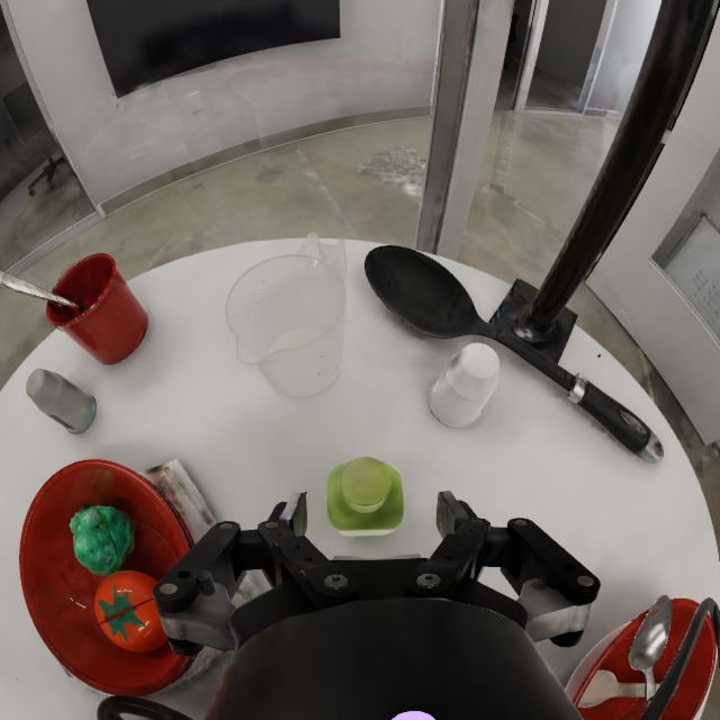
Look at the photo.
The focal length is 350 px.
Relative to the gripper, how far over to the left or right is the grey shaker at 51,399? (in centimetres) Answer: 27.0 cm left.
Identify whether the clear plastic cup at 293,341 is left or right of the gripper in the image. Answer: Left.
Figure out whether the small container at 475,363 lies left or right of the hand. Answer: Right.
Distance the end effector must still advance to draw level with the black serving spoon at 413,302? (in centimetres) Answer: 14.0 cm.
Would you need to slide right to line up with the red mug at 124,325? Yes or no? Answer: No.
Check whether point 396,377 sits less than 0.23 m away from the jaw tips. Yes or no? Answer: Yes.
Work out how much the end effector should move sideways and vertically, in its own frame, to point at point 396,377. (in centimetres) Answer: 2.4 cm right; 6.4 cm up.
